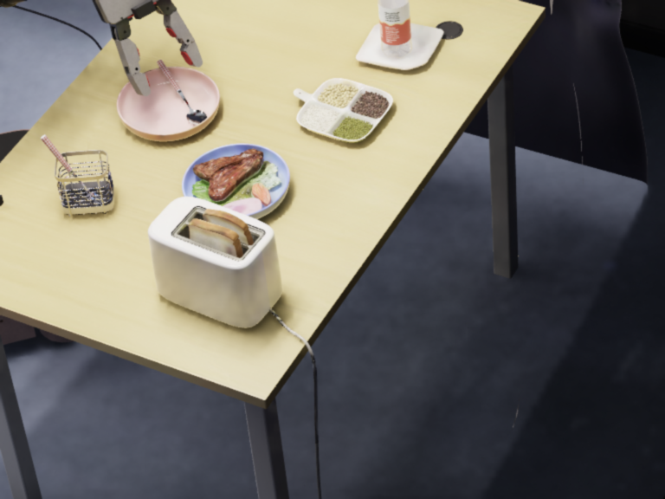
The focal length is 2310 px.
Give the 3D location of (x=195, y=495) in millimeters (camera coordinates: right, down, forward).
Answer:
(-290, 519, 4887)

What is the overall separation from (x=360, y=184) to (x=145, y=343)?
1.836 feet

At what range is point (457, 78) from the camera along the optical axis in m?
4.673

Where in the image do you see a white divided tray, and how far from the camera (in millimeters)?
(351, 120), 4586 millimeters

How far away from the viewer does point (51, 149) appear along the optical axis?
14.490ft

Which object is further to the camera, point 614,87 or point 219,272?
point 614,87

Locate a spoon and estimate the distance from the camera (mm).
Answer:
(198, 117), 4637 mm

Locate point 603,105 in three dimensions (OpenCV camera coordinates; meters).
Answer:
(0.626, -0.333, 5.336)

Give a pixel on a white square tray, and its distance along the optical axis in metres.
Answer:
(371, 50), 4.740 metres

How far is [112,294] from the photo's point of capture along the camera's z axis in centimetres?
430.4

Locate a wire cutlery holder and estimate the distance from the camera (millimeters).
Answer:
[67, 191], 4509 millimeters

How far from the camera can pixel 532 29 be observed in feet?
15.669

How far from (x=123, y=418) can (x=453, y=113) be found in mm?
1053

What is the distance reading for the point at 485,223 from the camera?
5.409m

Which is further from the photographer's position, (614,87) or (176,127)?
(614,87)

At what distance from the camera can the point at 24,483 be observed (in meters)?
4.810

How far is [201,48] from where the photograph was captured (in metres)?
4.801

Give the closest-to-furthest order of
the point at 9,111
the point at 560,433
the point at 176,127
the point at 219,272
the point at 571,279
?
1. the point at 219,272
2. the point at 176,127
3. the point at 560,433
4. the point at 571,279
5. the point at 9,111

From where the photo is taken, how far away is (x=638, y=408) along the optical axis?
16.296ft

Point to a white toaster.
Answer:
(207,272)

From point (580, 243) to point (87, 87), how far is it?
50.06 inches

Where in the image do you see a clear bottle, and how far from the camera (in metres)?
(397, 22), 4.657 metres

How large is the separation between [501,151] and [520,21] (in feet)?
1.116
